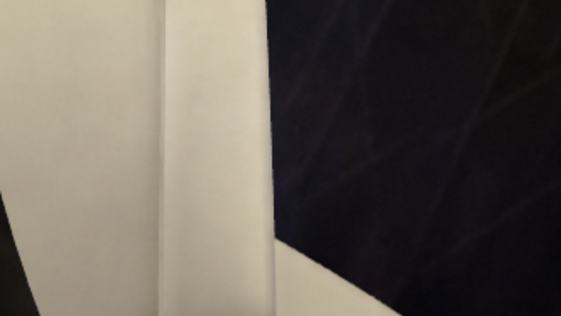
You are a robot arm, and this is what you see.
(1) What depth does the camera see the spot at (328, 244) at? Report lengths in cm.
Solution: About 100.4 centimeters from the camera.
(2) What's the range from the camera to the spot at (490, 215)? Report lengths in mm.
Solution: It's about 1053 millimeters away.
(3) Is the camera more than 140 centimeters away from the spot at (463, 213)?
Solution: Nope
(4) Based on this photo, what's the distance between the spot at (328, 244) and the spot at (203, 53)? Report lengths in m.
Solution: That's roughly 0.891 meters.
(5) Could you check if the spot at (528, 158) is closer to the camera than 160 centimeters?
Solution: Yep
